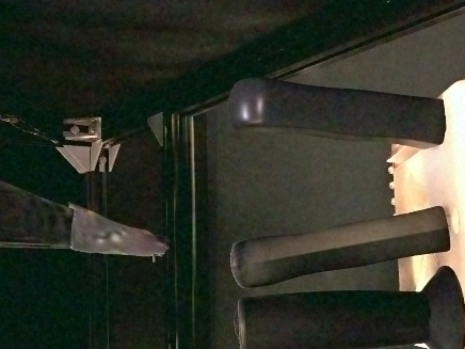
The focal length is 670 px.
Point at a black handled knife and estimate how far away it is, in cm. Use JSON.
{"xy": [298, 106], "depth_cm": 16.6}
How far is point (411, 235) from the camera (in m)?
0.168
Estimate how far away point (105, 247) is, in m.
0.201
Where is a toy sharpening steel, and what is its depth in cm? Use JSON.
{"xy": [305, 321], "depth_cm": 16.5}
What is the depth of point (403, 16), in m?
0.331
